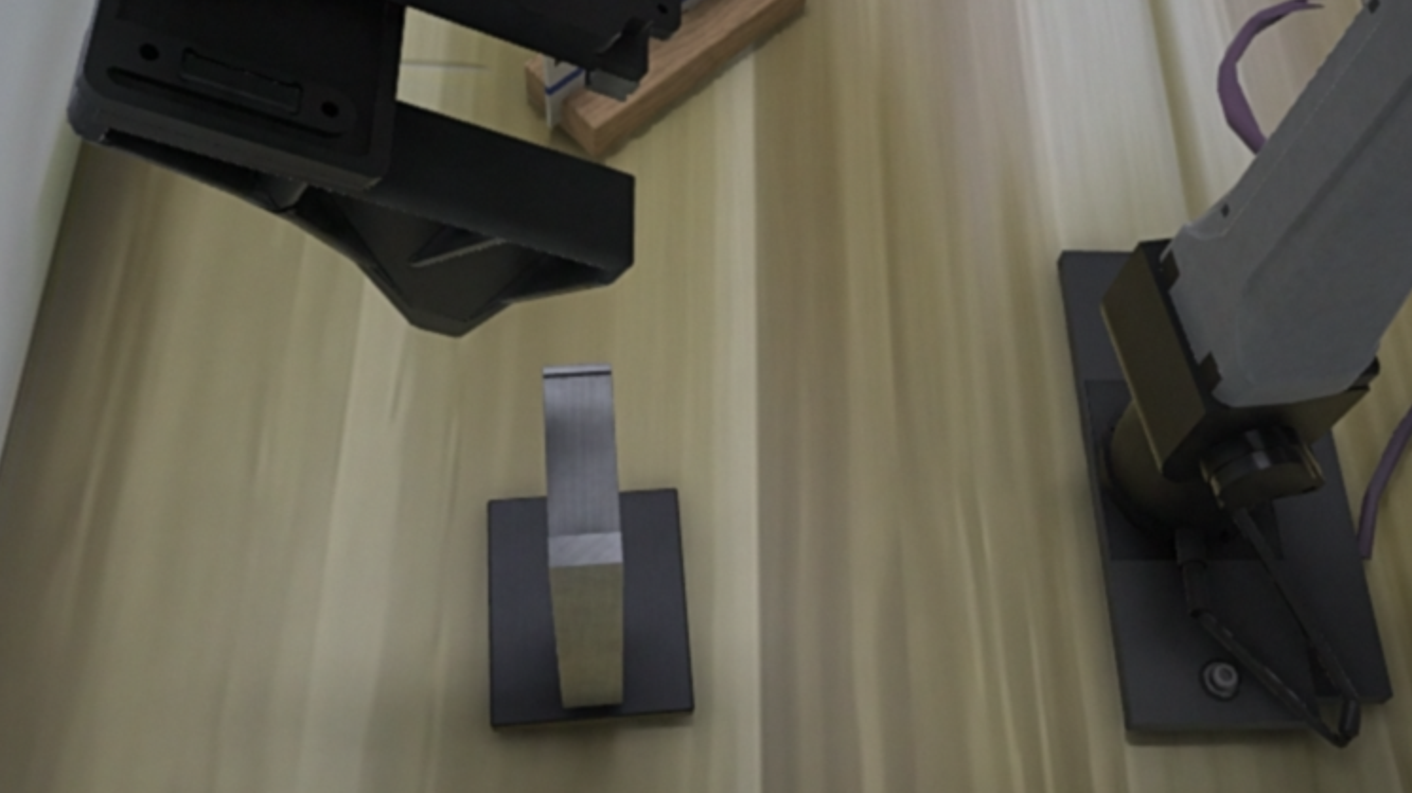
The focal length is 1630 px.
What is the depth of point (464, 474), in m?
0.67
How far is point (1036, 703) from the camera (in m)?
0.63
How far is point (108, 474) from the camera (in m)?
0.66
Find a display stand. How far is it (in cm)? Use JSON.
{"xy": [572, 614], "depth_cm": 52.1}
